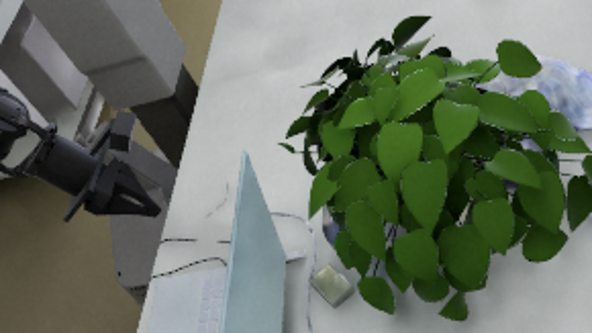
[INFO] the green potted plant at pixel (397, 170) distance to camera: 0.897 m
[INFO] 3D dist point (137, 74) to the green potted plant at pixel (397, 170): 0.798 m
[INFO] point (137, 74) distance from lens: 1.525 m
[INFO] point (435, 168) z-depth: 0.852 m
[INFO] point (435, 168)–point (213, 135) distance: 0.713 m
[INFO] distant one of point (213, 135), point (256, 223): Point (213, 135)
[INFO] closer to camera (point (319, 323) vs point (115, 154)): Point (319, 323)
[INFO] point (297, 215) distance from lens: 1.248 m
